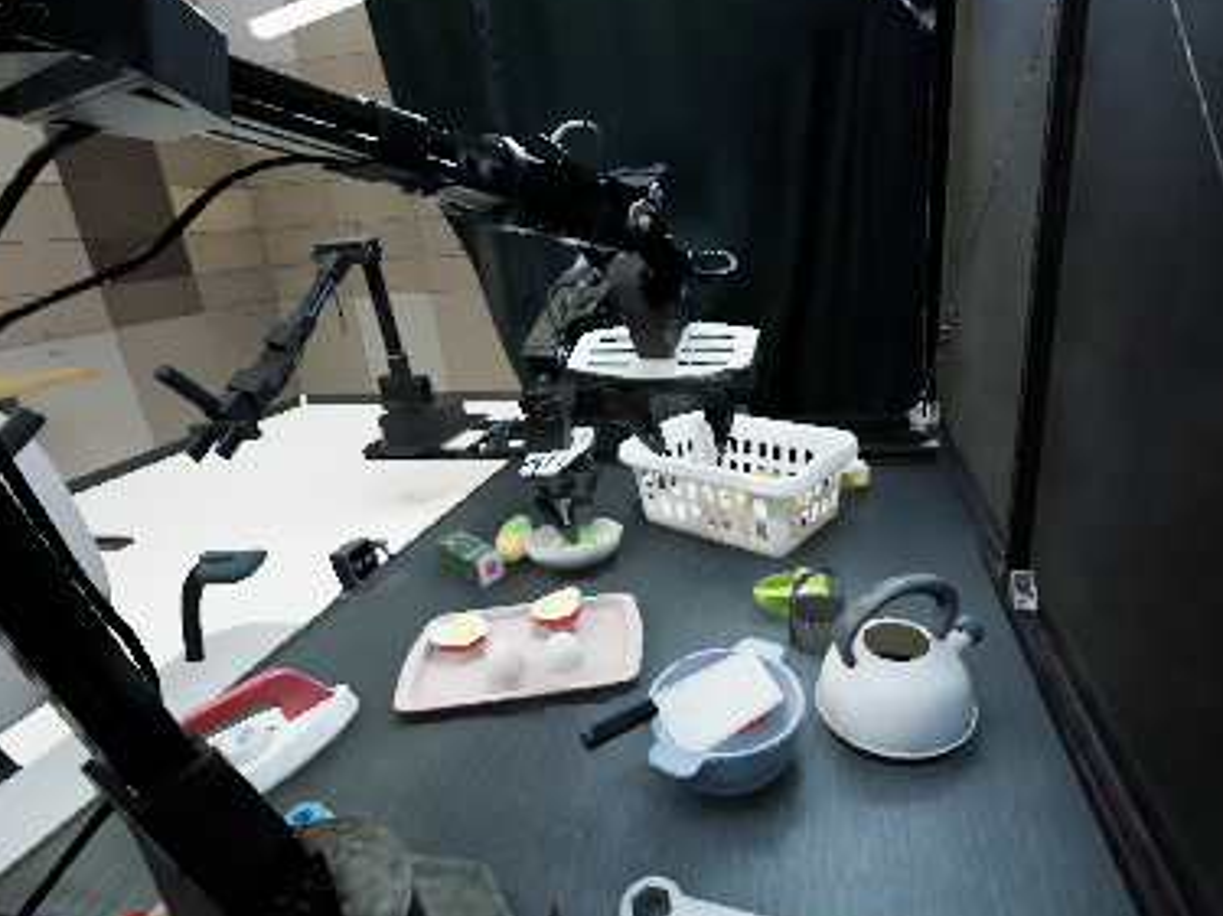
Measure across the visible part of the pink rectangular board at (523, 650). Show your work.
Real size ≈ 22.4 cm
Opposite edges: (404, 667), (642, 635)
Apparent size = √((642 - 404)² + (667 - 635)²) = 240 px
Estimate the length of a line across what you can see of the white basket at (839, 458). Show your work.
Real size ≈ 26.7 cm
Opposite edges: (632, 466), (837, 498)
Apparent size = √((837 - 632)² + (498 - 466)²) = 207 px
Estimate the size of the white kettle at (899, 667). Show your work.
Real size ≈ 14.1 cm
Opposite edges: (889, 765), (909, 574)
Apparent size = √((909 - 889)² + (765 - 574)²) = 192 px
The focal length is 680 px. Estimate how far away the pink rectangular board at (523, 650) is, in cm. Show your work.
Depth = focal length × real size / apparent size = 680 × 22.4 / 240 = 63.5 cm
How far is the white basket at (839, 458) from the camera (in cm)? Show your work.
Depth = focal length × real size / apparent size = 680 × 26.7 / 207 = 87.7 cm
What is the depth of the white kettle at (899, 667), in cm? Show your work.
Depth = focal length × real size / apparent size = 680 × 14.1 / 192 = 49.9 cm
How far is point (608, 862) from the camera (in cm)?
44.6
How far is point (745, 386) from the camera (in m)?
0.506
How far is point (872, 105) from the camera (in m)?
1.092
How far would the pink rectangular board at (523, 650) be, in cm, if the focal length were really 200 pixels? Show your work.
Depth = focal length × real size / apparent size = 200 × 22.4 / 240 = 18.7 cm
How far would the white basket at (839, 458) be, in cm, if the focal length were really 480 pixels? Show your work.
Depth = focal length × real size / apparent size = 480 × 26.7 / 207 = 61.9 cm
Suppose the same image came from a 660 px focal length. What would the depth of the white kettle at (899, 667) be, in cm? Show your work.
Depth = focal length × real size / apparent size = 660 × 14.1 / 192 = 48.5 cm
